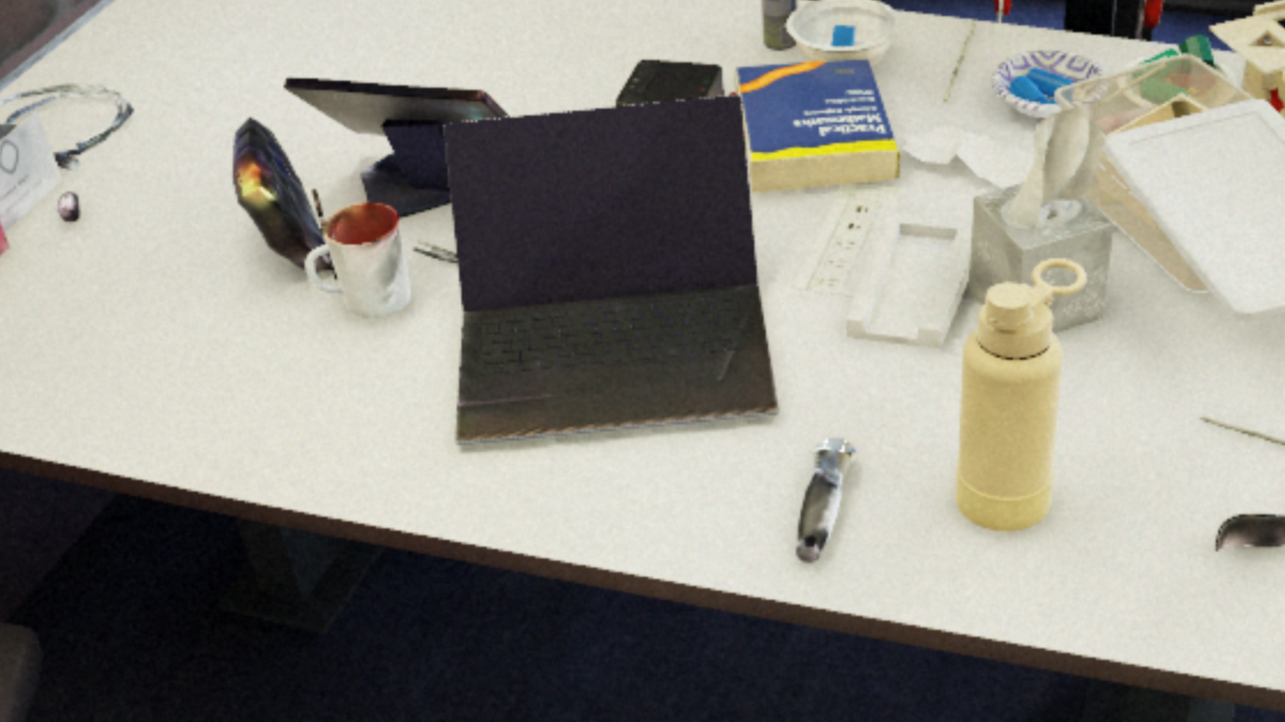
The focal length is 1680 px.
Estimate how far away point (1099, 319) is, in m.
1.863
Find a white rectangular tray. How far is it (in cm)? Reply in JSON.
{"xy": [912, 294], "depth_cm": 190.9}
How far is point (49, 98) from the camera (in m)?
2.408
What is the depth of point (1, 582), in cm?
267.1
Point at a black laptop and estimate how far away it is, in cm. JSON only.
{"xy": [584, 247], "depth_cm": 193.8}
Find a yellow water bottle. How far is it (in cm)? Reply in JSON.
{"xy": [1011, 358], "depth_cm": 150.7}
